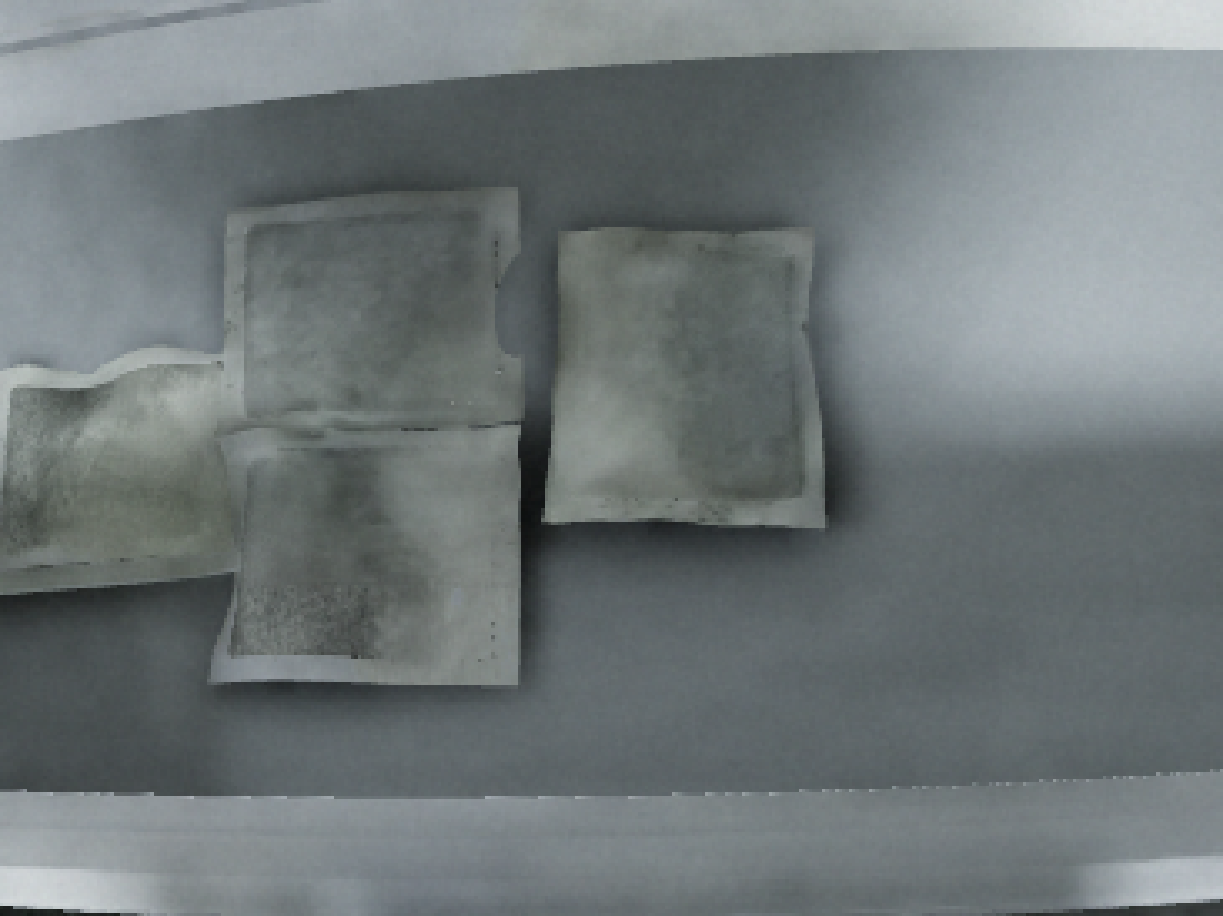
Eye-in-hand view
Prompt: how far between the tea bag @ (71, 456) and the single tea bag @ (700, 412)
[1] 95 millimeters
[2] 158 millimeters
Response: 2

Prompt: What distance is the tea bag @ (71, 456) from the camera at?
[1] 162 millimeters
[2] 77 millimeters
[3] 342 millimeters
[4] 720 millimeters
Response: 3

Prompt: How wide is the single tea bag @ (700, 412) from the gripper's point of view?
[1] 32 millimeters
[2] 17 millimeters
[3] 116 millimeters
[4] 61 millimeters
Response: 4

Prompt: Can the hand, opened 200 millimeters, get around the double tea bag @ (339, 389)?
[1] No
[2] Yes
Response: 2

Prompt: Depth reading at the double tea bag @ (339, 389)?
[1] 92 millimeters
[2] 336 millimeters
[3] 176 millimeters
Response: 2

